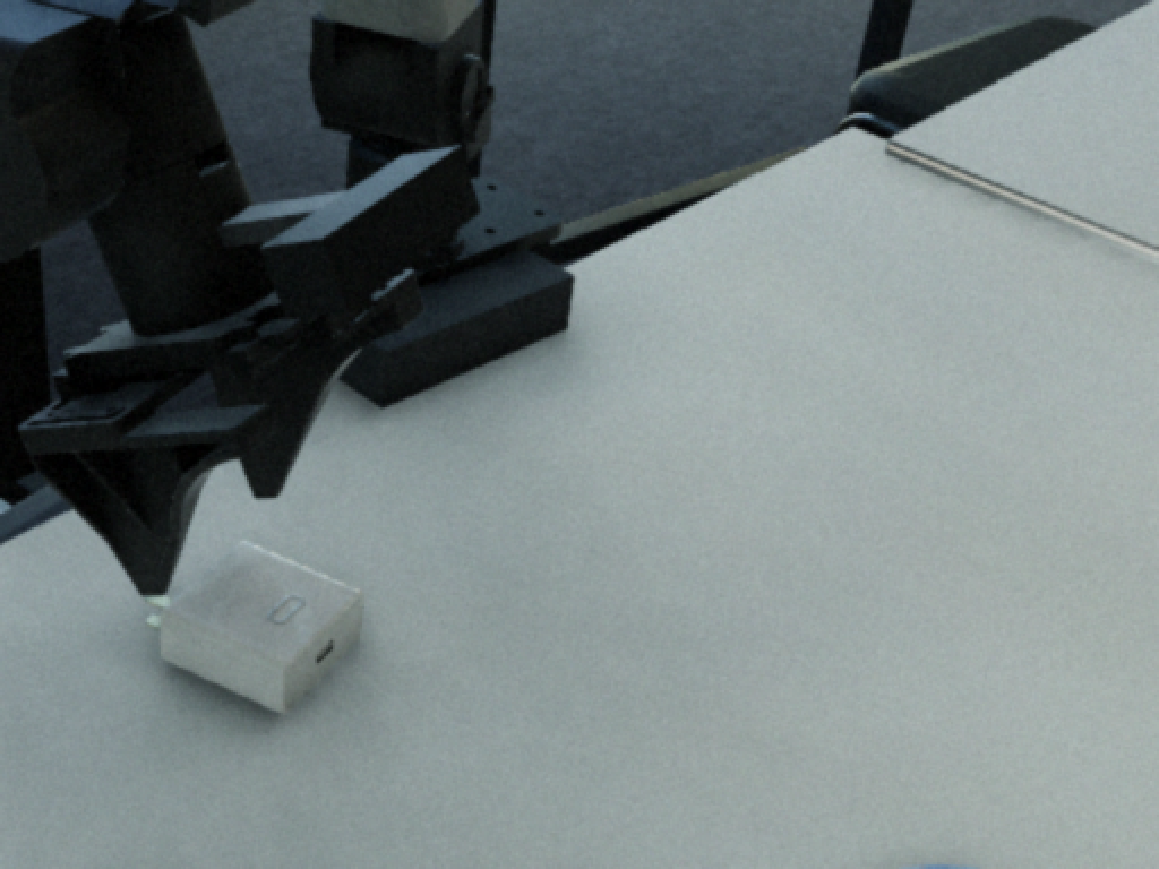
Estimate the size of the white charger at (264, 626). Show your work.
True size ≈ 6.9 cm
Endpoints: (186, 590), (339, 660)
Size in pixels = √((339 - 186)² + (660 - 590)²) = 168 px
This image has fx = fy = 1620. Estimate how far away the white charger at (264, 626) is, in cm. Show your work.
Depth = focal length · true size / size in pixels = 1620 · 6.9 / 168 = 66.5 cm
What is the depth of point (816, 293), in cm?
100.3
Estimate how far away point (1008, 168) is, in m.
1.172
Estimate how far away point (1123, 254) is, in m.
1.104
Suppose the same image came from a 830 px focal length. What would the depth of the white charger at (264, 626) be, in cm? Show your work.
Depth = focal length · true size / size in pixels = 830 · 6.9 / 168 = 34.1 cm
